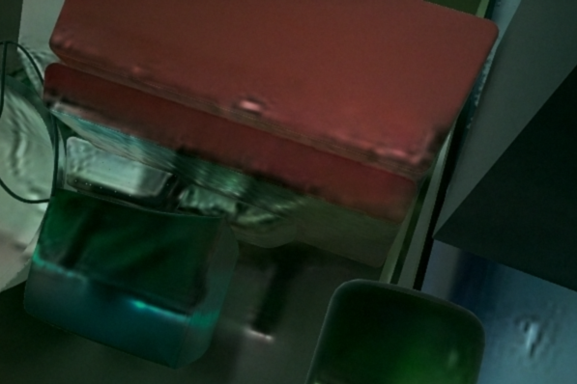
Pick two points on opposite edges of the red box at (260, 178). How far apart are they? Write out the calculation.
Actual size ≈ 21.7 cm
Endpoints: (44, 106), (401, 225)
Apparent size = √((401 - 44)² + (225 - 106)²) = 376 px
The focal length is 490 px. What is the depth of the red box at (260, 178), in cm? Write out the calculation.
Distance from the camera = focal length × actual size / apparent size = 490 × 21.7 / 376 = 28.3 cm
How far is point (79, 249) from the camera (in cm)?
30.5
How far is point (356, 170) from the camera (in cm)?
27.7
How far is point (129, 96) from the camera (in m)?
0.287
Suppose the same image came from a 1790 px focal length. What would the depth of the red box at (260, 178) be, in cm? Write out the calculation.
Distance from the camera = focal length × actual size / apparent size = 1790 × 21.7 / 376 = 103.3 cm
